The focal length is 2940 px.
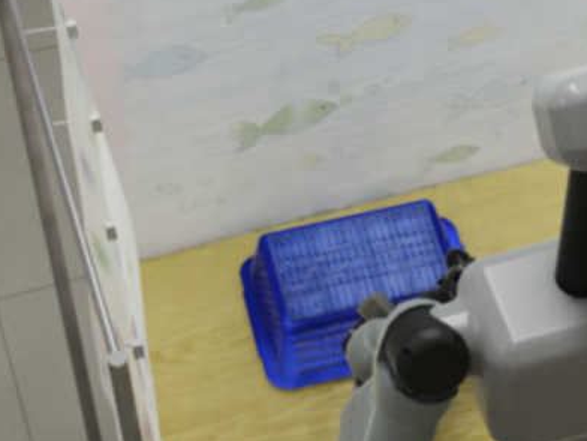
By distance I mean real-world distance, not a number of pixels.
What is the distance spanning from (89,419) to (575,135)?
1.68 m

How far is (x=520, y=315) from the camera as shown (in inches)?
148.53

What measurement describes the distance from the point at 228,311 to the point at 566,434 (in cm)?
88.0

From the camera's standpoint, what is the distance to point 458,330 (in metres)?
3.79

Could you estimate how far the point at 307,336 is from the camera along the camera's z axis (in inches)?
175.87

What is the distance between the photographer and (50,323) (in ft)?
18.23

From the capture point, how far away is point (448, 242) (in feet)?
15.13

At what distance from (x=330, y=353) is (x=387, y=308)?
0.29 m

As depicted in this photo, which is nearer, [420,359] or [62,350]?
[420,359]

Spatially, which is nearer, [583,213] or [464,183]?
[583,213]

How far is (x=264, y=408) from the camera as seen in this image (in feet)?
14.74

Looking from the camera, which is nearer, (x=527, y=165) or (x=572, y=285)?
(x=572, y=285)

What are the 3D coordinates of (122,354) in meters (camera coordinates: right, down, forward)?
(-0.209, 0.163, 3.589)

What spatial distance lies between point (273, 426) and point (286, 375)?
0.281 feet

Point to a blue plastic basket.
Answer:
(268,306)

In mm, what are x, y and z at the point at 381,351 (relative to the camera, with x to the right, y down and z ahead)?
(115, 172, 3849)

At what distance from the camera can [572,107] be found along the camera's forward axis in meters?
3.55

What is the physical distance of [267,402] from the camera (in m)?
4.50
